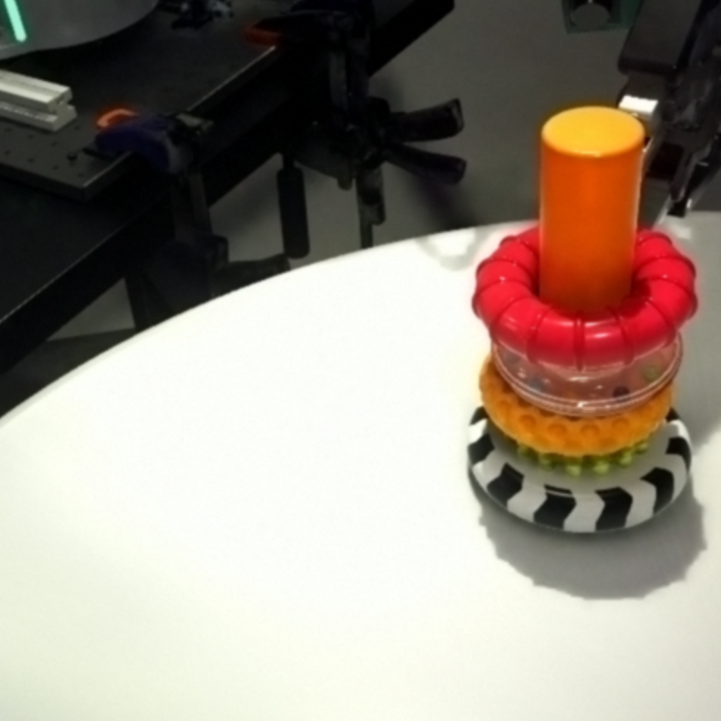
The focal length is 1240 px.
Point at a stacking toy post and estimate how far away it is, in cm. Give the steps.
Position in the image: (593, 179)
Edges: (541, 207), (638, 209)
Size in pixels = √((638 − 541)² + (209 − 207)²) = 97 px
True size ≈ 3.9 cm
Depth = focal length × true size / size in pixels = 1240 × 3.9 / 97 = 49.9 cm
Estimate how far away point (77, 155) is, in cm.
89.7
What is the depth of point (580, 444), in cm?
55.2
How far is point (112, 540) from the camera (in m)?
0.625
